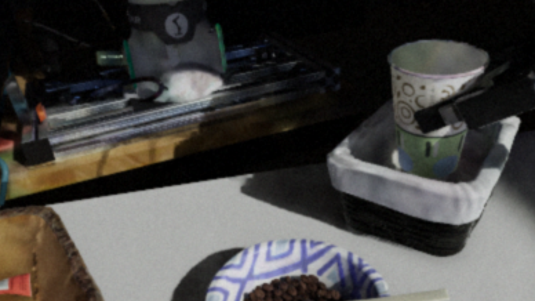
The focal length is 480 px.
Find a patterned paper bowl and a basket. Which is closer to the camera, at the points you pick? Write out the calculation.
Patterned paper bowl: at (229, 279), depth ≈ 42.2 cm
Basket: at (386, 220), depth ≈ 48.1 cm
Depths: 42.2 < 48.1
Answer: patterned paper bowl
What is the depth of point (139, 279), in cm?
47.7
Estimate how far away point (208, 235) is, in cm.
53.0
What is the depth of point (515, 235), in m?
0.490
